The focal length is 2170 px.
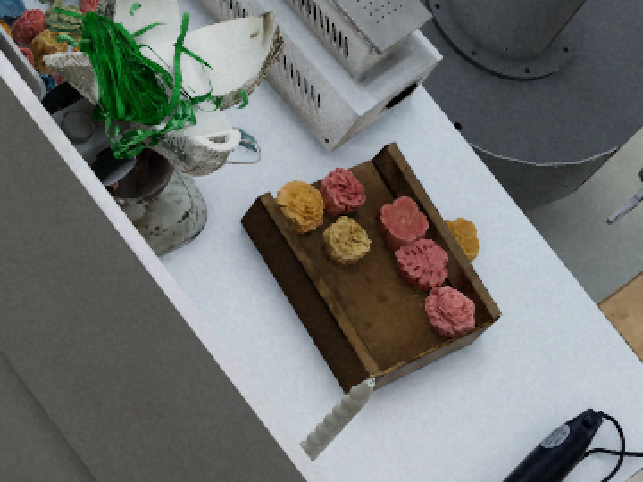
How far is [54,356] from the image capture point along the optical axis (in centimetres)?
210.5

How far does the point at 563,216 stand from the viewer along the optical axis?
350.8 cm

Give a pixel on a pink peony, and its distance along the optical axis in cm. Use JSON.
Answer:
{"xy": [456, 307], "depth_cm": 228.5}

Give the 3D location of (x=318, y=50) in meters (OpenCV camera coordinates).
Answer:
(-0.003, -0.205, 2.335)

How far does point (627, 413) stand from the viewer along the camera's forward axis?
2.386m

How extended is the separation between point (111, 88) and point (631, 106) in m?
1.400

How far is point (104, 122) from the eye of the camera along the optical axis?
200.8 centimetres

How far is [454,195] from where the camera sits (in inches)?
95.68

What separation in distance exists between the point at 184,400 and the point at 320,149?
499 mm

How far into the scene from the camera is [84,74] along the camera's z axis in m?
1.926

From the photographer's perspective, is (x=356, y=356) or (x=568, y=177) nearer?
(x=356, y=356)

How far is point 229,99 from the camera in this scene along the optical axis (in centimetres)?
203.7

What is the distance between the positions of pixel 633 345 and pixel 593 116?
0.794 meters

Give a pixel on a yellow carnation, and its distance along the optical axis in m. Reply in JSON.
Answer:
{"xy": [336, 241], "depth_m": 2.268}

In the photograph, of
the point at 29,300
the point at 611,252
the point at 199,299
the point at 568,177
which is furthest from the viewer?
the point at 611,252

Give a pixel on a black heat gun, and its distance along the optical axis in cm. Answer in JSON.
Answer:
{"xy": [565, 445], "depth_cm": 227.1}

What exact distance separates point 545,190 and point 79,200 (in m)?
1.342

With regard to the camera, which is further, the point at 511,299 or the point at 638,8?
the point at 638,8

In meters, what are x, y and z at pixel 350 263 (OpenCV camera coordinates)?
(0.031, 0.024, 2.283)

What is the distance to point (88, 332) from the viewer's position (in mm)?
2039
